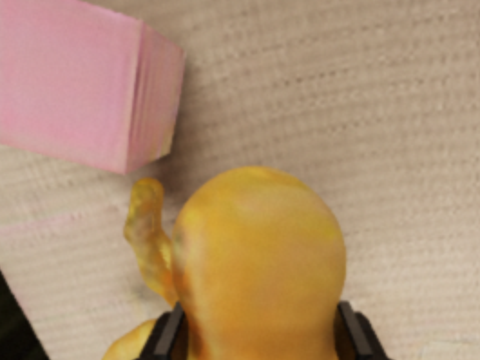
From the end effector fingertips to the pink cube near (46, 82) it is 14.9cm.
